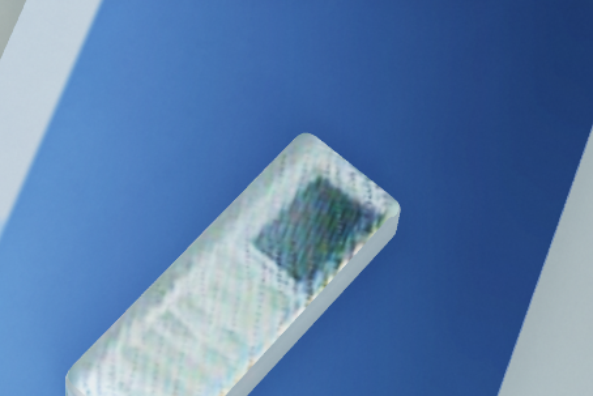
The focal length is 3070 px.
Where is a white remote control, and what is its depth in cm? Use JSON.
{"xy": [238, 305], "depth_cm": 95.9}
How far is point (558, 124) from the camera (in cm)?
101.2
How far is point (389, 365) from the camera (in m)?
0.972
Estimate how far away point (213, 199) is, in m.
0.993
